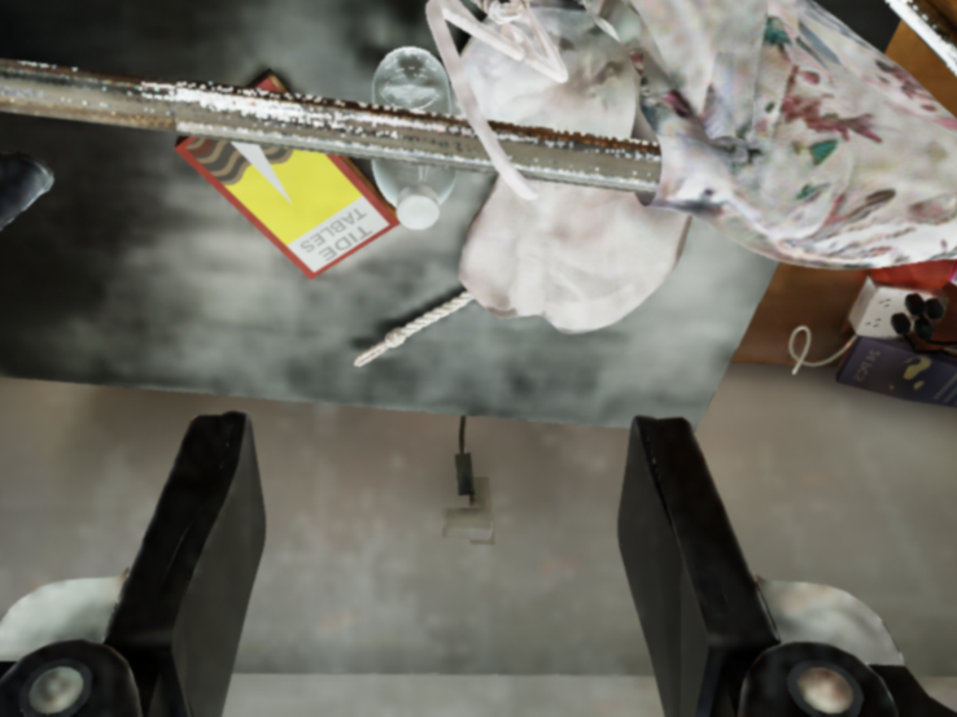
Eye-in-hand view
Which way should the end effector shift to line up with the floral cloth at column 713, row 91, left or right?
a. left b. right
b. right

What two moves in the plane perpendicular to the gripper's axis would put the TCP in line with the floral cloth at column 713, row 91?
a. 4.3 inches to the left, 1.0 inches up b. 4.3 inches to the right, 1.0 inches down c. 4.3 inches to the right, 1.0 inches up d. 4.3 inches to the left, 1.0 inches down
b. 4.3 inches to the right, 1.0 inches down

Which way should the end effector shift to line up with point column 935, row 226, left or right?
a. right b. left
a. right

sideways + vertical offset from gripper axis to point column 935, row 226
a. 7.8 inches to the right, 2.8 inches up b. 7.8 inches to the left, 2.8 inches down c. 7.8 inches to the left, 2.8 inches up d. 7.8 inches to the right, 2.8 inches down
d. 7.8 inches to the right, 2.8 inches down

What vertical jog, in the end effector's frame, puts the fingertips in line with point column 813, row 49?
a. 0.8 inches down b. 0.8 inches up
a. 0.8 inches down

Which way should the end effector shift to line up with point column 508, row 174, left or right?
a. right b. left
a. right

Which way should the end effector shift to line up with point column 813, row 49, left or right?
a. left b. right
b. right

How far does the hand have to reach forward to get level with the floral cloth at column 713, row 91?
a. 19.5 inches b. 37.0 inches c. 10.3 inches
c. 10.3 inches

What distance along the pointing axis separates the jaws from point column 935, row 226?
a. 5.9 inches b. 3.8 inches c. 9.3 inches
c. 9.3 inches

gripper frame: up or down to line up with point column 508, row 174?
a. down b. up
a. down

